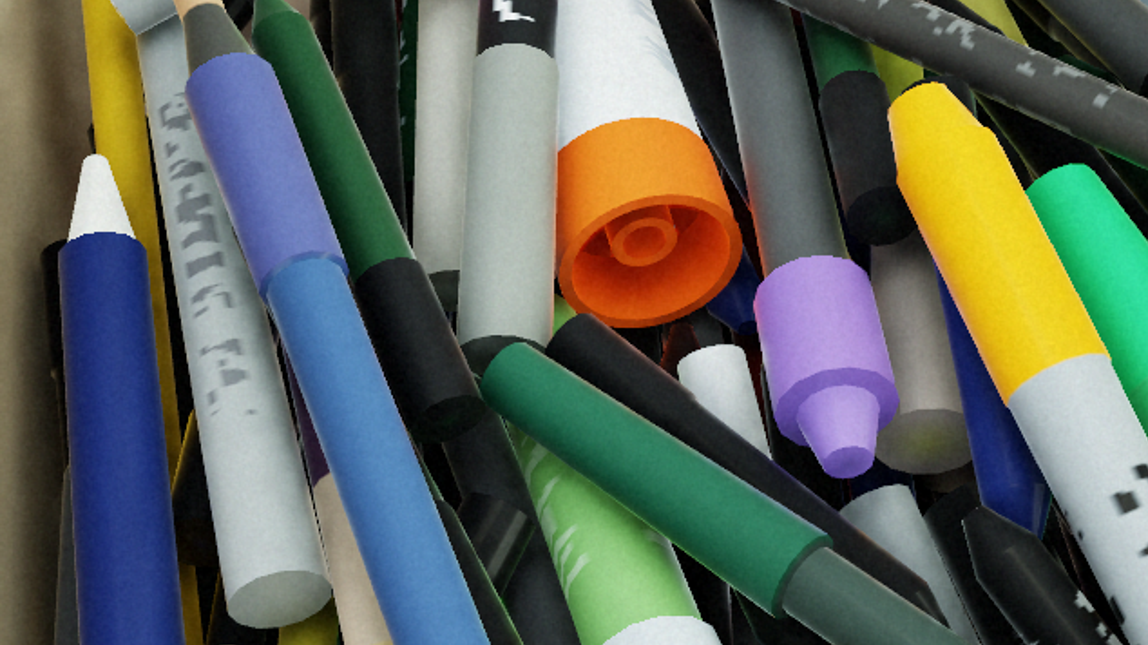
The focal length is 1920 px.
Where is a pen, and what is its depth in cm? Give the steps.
Location: (138, 640)
Opposite edges: (72, 509), (171, 503)
Apparent span = √((171 - 72)² + (509 - 503)²) = 99 px
Physical span ≈ 1.1 cm
Distance = focal length · physical span / apparent span = 1920 · 1.1 / 99 = 21.3 cm
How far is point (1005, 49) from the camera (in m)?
0.246
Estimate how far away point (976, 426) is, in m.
0.224
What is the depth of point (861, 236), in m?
0.240
